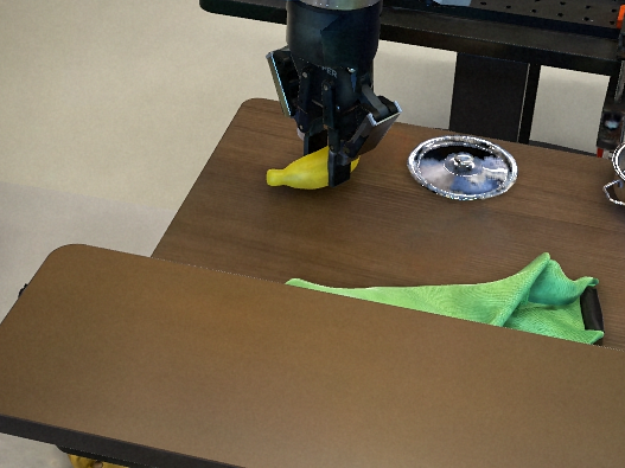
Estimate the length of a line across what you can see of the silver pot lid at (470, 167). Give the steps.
Real size ≈ 9.9 cm
Opposite edges: (408, 167), (517, 167)
Size in the image = 517 - 408 = 109 px
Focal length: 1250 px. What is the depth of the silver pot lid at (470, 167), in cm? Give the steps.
Depth = focal length × real size / size in the image = 1250 × 9.9 / 109 = 113.5 cm
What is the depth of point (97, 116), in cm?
240.2
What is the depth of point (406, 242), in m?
1.028
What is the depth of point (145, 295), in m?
0.765
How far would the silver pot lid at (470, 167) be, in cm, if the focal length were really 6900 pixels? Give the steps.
Depth = focal length × real size / size in the image = 6900 × 9.9 / 109 = 626.7 cm
